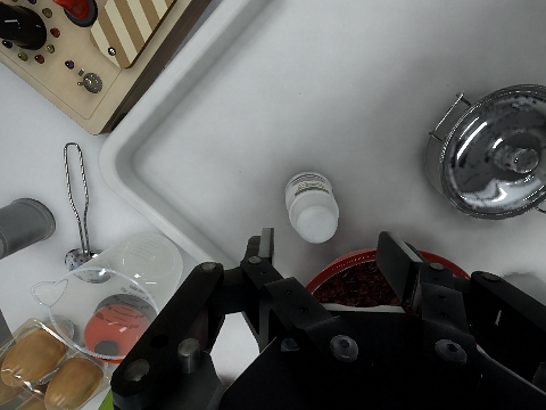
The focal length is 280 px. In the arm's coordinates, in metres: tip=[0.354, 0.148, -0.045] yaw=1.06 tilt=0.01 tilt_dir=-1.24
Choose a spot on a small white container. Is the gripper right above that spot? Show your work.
Small white container: pixel (311, 218)
Going straight down, the gripper lands at: (319, 227)
Offset right in the picture ≈ -0.006 m
Offset up in the picture ≈ 0.007 m
Picture right, in the arm's axes = (cos(yaw), sin(yaw)) = (cos(1.06), sin(1.06)) = (0.489, 0.872)
Picture up, in the arm's axes = (-sin(yaw), cos(yaw)) = (-0.872, 0.489)
Move = offset right * picture right + offset up * picture up = -0.006 * (0.489, 0.872) + 0.007 * (-0.872, 0.489) = (-0.009, -0.002) m
Target = tip + move = (0.354, 0.148) + (-0.009, -0.002) = (0.345, 0.146) m
Distance to move = sqrt((-0.009)^2 + (-0.002)^2) = 0.009 m
Lined up (within 0.02 m)? 0.009 < 0.02, so yes
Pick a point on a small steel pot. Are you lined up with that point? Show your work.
Small steel pot: pixel (452, 119)
Going straight down, the gripper lands at: (319, 227)
Offset right in the picture ≈ 0.102 m
Offset up in the picture ≈ 0.072 m
Picture right, in the arm's axes = (cos(yaw), sin(yaw)) = (cos(1.06), sin(1.06)) = (0.489, 0.872)
Picture up, in the arm's axes = (-sin(yaw), cos(yaw)) = (-0.872, 0.489)
Move = offset right * picture right + offset up * picture up = 0.102 * (0.489, 0.872) + 0.072 * (-0.872, 0.489) = (-0.013, 0.124) m
Target = tip + move = (0.354, 0.148) + (-0.013, 0.124) = (0.341, 0.272) m
Distance to move = sqrt((-0.013)^2 + 0.124^2) = 0.125 m
Lined up (within 0.02 m)? 0.125 >= 0.02, so no
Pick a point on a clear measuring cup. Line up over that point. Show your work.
Clear measuring cup: pixel (130, 277)
Going straight down, the gripper lands at: (319, 227)
Offset right in the picture ≈ -0.130 m
Offset up in the picture ≈ -0.041 m
Picture right, in the arm's axes = (cos(yaw), sin(yaw)) = (cos(1.06), sin(1.06)) = (0.489, 0.872)
Picture up, in the arm's axes = (-sin(yaw), cos(yaw)) = (-0.872, 0.489)
Move = offset right * picture right + offset up * picture up = -0.130 * (0.489, 0.872) + (-0.041) * (-0.872, 0.489) = (-0.028, -0.133) m
Target = tip + move = (0.354, 0.148) + (-0.028, -0.133) = (0.326, 0.015) m
Distance to move = sqrt((-0.028)^2 + (-0.133)^2) = 0.136 m
Lined up already (within 0.02 m)? 0.136 >= 0.02, so no
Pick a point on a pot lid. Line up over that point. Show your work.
Pot lid: pixel (489, 179)
Going straight down, the gripper lands at: (319, 227)
Offset right in the picture ≈ 0.126 m
Offset up in the picture ≈ 0.031 m
Picture right, in the arm's axes = (cos(yaw), sin(yaw)) = (cos(1.06), sin(1.06)) = (0.489, 0.872)
Picture up, in the arm's axes = (-sin(yaw), cos(yaw)) = (-0.872, 0.489)
Move = offset right * picture right + offset up * picture up = 0.126 * (0.489, 0.872) + 0.031 * (-0.872, 0.489) = (0.035, 0.125) m
Target = tip + move = (0.354, 0.148) + (0.035, 0.125) = (0.389, 0.273) m
Distance to move = sqrt(0.035^2 + 0.125^2) = 0.130 m
Lined up already (within 0.02 m)? 0.130 >= 0.02, so no
